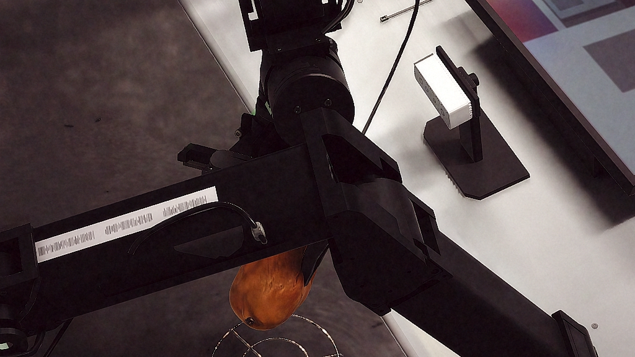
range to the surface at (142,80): 2.00 m.
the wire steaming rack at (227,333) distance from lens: 1.78 m.
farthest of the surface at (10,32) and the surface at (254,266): The surface at (10,32).
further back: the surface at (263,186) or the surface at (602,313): The surface at (602,313).
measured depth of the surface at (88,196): 1.92 m.
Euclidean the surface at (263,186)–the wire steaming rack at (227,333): 0.43 m.
